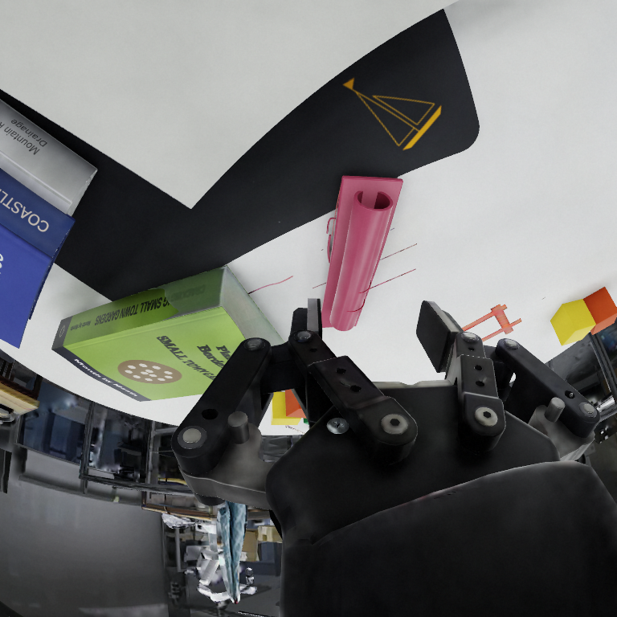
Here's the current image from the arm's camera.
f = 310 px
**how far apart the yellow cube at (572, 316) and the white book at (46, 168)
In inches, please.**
23.9 in

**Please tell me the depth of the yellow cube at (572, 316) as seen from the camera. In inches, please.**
I'd say 13.6 in.

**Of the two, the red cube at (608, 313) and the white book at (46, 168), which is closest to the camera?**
It's the white book.

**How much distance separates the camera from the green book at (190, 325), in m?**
It's about 0.254 m away.

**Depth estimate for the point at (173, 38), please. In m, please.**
It's about 0.083 m away.

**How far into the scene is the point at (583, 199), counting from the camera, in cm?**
The depth is 20.7 cm.

